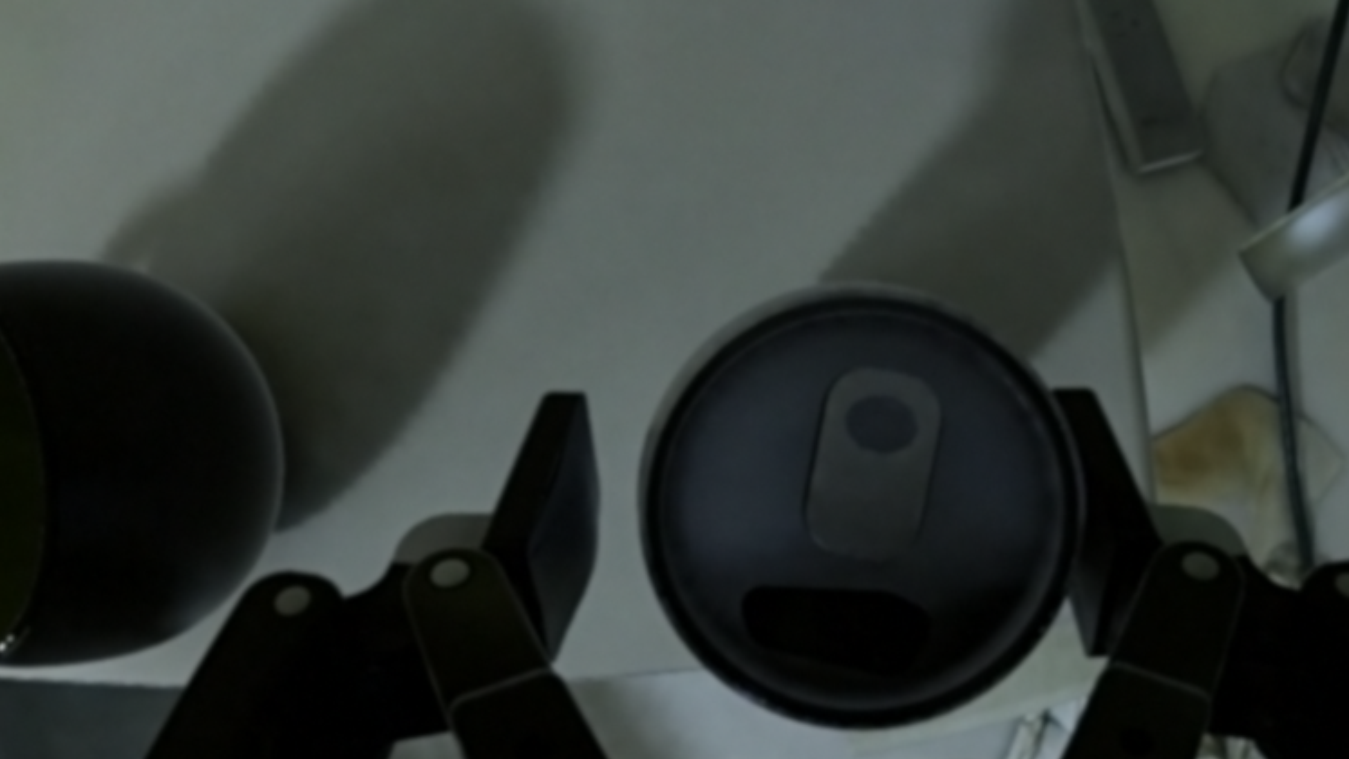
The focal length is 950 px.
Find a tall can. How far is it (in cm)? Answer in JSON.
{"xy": [928, 568], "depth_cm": 11.3}
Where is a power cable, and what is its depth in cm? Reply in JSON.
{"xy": [1328, 60], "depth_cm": 45.0}
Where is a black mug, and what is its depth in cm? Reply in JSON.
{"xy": [120, 494], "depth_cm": 15.9}
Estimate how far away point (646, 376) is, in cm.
26.0
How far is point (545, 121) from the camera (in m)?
0.27
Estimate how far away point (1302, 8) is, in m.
0.60
